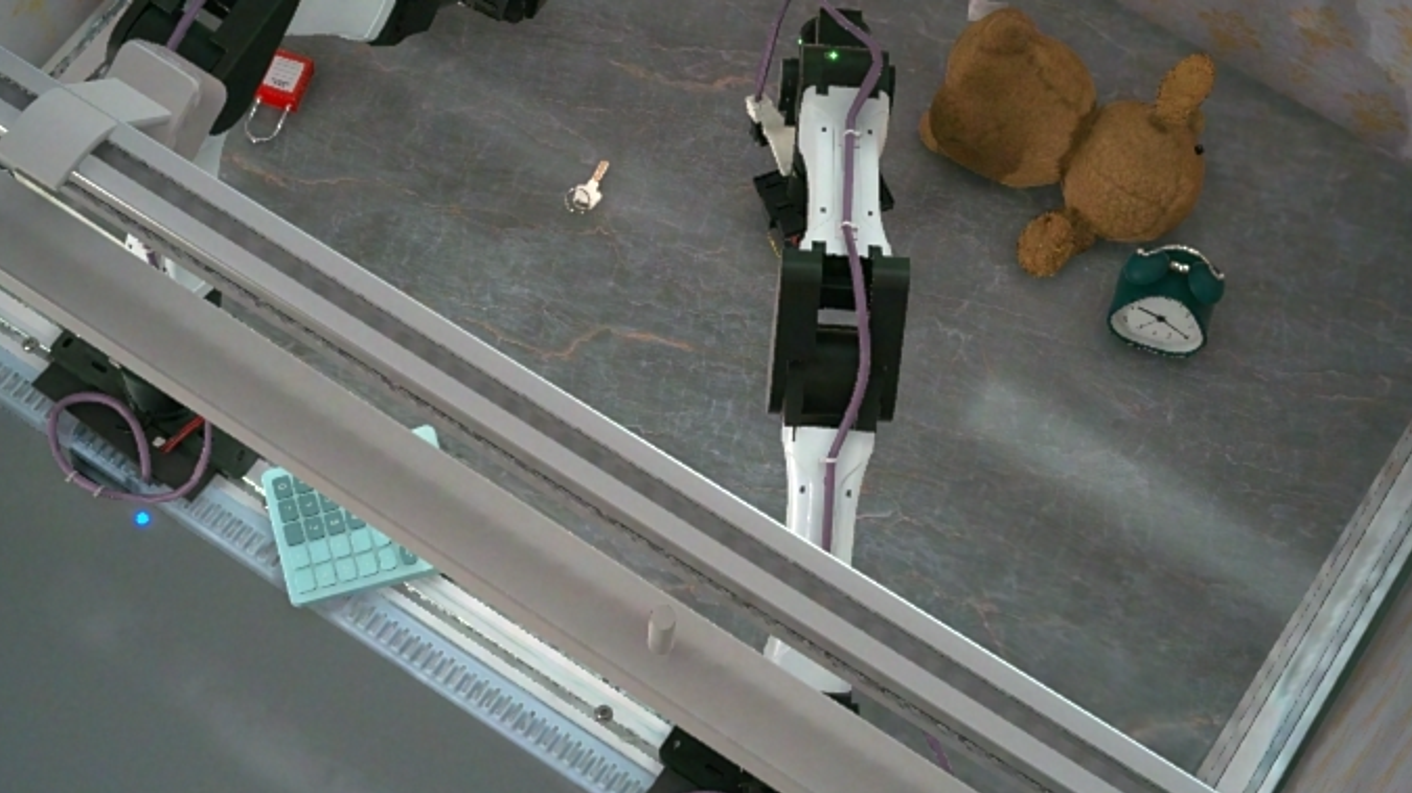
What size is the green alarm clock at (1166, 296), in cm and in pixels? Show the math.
Actual size ≈ 9.4 cm
Edge pixels: (1149, 351), (1183, 247)
Apparent size = √((1183 - 1149)² + (351 - 247)²) = 109 px
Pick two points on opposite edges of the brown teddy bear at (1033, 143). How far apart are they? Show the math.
Actual size ≈ 23.8 cm
Edge pixels: (923, 115), (1202, 187)
Apparent size = √((1202 - 923)² + (187 - 115)²) = 288 px
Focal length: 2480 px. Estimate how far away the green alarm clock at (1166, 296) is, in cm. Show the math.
Depth = focal length · actual size / apparent size = 2480 · 9.4 / 109 = 213.9 cm
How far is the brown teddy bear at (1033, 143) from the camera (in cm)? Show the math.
Depth = focal length · actual size / apparent size = 2480 · 23.8 / 288 = 204.9 cm
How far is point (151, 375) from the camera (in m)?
1.012
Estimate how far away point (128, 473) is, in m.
2.007
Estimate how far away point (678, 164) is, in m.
2.135
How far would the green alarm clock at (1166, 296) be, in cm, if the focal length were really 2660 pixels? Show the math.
Depth = focal length · actual size / apparent size = 2660 · 9.4 / 109 = 229.4 cm
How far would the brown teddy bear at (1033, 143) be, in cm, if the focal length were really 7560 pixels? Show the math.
Depth = focal length · actual size / apparent size = 7560 · 23.8 / 288 = 624.8 cm
